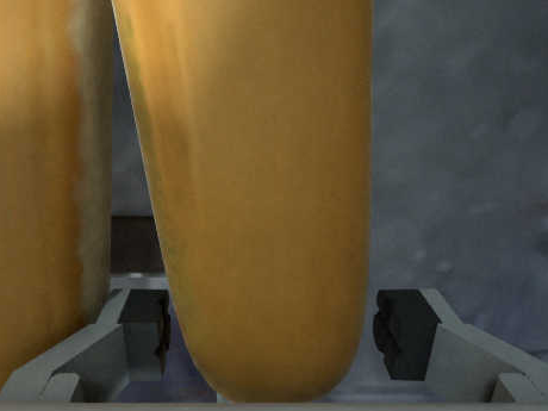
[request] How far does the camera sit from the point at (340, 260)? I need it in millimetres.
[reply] Maybe 84 mm.
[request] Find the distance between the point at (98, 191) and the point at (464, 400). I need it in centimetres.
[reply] It's about 9.6 cm.
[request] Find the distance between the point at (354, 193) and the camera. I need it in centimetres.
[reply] Roughly 8.1 cm.
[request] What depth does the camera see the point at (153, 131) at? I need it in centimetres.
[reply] Close to 7.5 cm.
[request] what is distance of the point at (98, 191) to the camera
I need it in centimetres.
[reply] Roughly 9.3 cm.
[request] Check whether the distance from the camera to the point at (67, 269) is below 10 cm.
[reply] Yep
